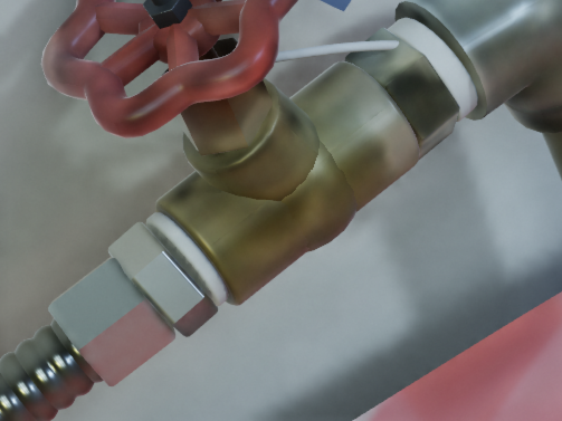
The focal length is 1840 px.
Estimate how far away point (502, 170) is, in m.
0.478
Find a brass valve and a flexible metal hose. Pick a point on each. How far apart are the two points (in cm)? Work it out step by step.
Brass valve: pixel (344, 137), depth ≈ 37.4 cm
Flexible metal hose: pixel (102, 331), depth ≈ 36.4 cm
Gap in the image plane ≈ 6.1 cm
Depth gap = 37.4 − 36.4 = 1.0 cm
Total distance = √(gap in the image plane² + depth gap²) = √(6.1² + 1.0²) = 6.2 cm
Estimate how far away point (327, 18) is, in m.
0.419
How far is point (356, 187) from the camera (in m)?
0.377
